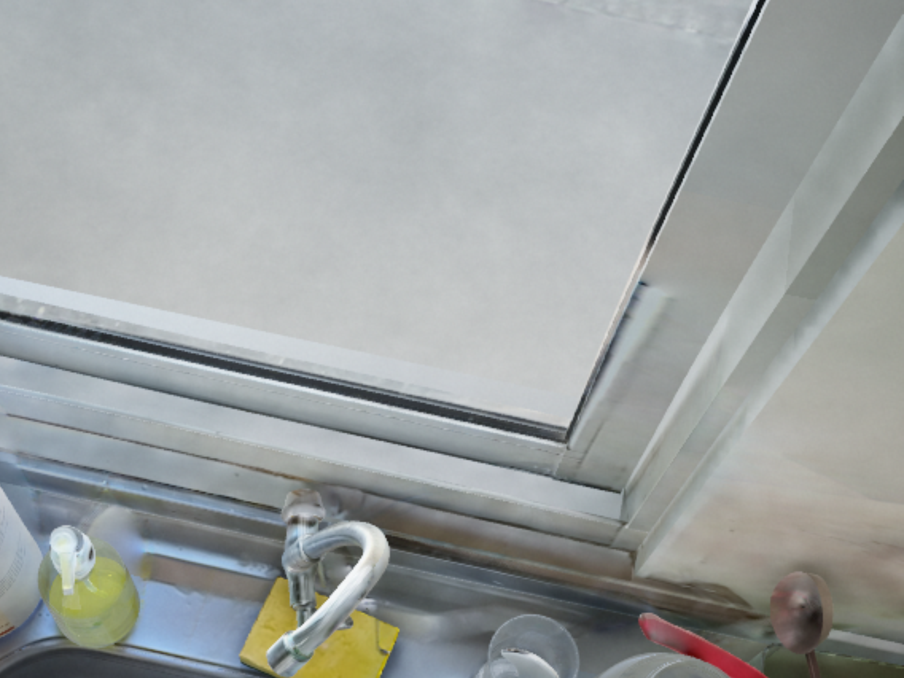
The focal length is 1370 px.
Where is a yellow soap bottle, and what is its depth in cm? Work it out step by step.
Pixel: (101, 583)
Opposite edges: (46, 607), (123, 564)
Span in pixels = sqrt((123 - 46)**2 + (607 - 564)**2) = 88 px
Physical span ~ 6.2 cm
Distance = focal length * physical span / span in pixels = 1370 * 6.2 / 88 = 96.5 cm
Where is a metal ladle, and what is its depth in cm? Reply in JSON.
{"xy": [806, 626], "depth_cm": 95.9}
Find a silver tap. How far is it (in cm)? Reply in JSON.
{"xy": [311, 548], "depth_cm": 97.6}
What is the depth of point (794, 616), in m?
0.964
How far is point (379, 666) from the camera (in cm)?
104.4
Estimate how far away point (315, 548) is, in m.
0.971
